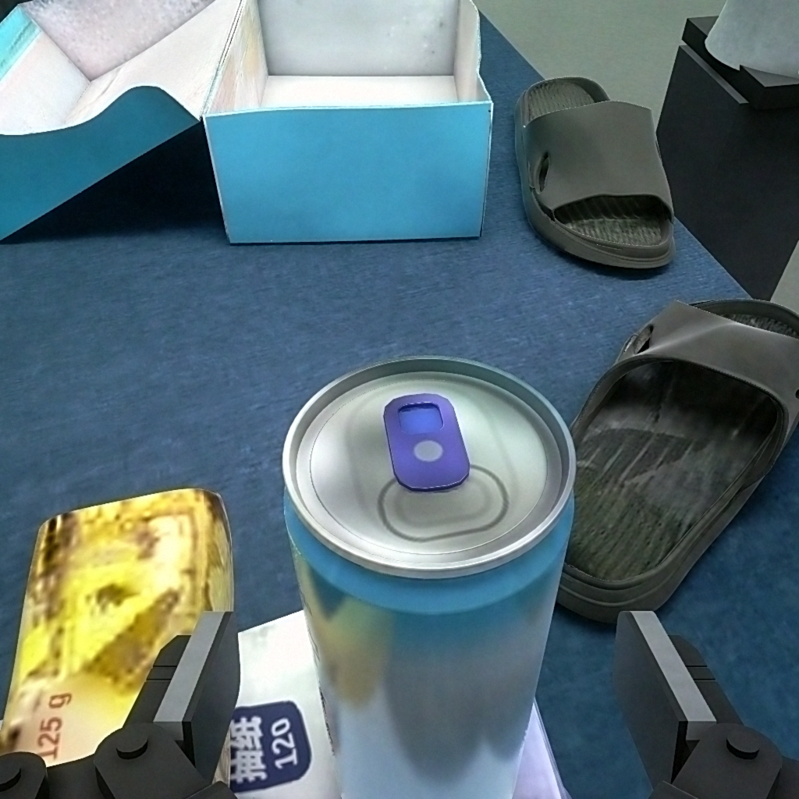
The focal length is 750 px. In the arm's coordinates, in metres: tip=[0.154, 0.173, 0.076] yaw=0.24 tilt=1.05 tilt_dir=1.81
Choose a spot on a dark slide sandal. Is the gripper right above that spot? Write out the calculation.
Dark slide sandal: pixel (569, 203)
Where the gripper would land: (418, 750)
Offset right in the picture ≈ 0.119 m
Offset up in the picture ≈ 0.406 m
Picture right, in the arm's axes = (cos(yaw), sin(yaw)) = (cos(0.24), sin(0.24)) = (0.971, 0.238)
Picture up, in the arm's axes = (-sin(yaw), cos(yaw)) = (-0.238, 0.971)
Move = offset right · picture right + offset up · picture up = 0.119 · (0.971, 0.238) + 0.406 · (-0.238, 0.971) = (0.019, 0.423) m
New position = tip + move = (0.154, 0.173) + (0.019, 0.423) = (0.173, 0.596) m
Length of the move = √(0.019² + 0.423²) = 0.423 m
Lined up (within 0.02 m)? 0.423 ≥ 0.02, so no
